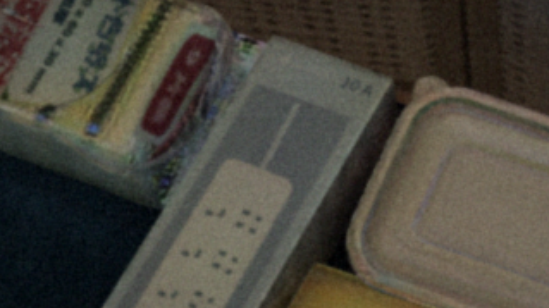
Is it more than 2 meters from the camera to the white power strip box at [209, 250]?
No.
Find out if the point at [376, 38] is farther than 1 meter from the camera
Yes.
what depth is the point at [23, 167] at
Answer in m. Leave out the unit.
1.095
